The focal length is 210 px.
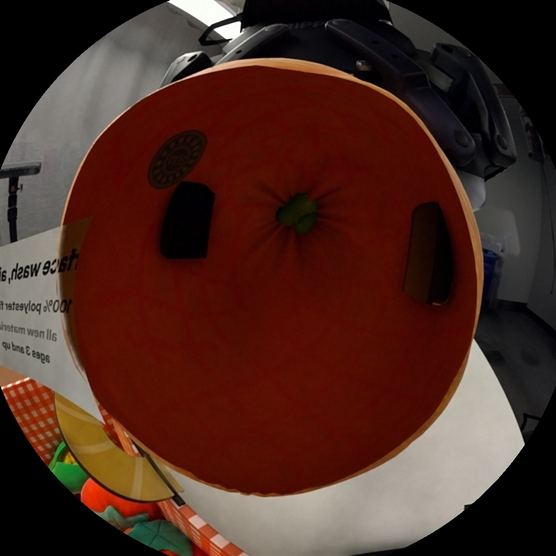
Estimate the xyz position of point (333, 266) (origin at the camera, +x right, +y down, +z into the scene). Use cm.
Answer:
(2.7, -0.5, 9.9)

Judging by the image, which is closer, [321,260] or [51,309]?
[51,309]

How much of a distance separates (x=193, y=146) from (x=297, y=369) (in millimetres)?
80

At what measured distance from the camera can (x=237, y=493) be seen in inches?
3.64

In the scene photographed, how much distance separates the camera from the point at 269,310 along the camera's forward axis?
0.314 feet

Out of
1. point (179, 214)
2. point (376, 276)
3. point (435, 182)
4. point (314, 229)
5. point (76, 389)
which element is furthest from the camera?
point (314, 229)

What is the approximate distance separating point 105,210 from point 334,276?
93 mm

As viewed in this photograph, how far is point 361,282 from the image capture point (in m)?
0.09

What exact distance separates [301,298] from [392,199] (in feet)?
0.20

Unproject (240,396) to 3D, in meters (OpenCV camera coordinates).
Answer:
(-0.011, 0.035, 0.052)

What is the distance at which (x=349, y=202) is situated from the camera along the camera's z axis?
0.287 feet

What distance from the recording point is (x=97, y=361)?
0.066 ft

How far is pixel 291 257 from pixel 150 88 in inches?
63.84

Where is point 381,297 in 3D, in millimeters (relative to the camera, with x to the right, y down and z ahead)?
(42, 8, 75)

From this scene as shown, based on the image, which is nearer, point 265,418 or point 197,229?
point 265,418

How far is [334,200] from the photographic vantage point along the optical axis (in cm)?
9.1

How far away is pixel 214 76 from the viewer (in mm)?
18

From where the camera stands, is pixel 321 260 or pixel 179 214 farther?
pixel 321 260

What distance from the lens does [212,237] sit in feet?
0.28

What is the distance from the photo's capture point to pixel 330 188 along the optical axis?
8.7cm

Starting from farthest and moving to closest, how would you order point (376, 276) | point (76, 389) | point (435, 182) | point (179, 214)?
point (376, 276), point (179, 214), point (435, 182), point (76, 389)

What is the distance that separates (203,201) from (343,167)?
5.9cm
